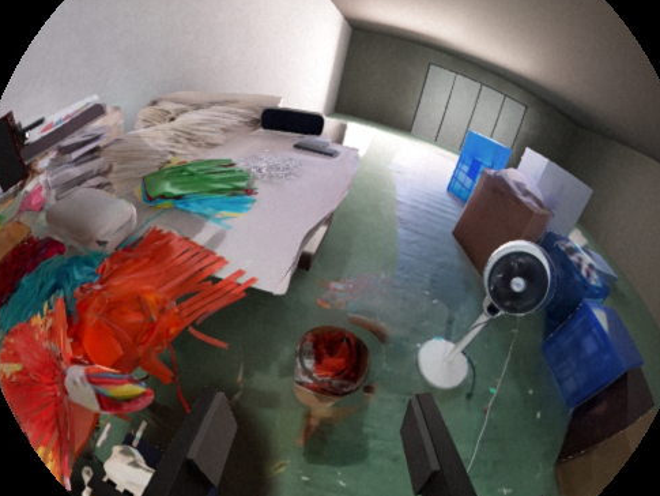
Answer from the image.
Input: Estimate the real-world distance between the dark red round container at (321, 378) and the spot at (346, 149).
Output: 89.5 centimeters
Input: Judge whether the spot at (208, 263) lies more than 40 centimeters away from the camera. Return a boolean.
Output: false
Input: The black rounded block at (290, 124) is how far from the camera?
Output: 99.9 centimeters
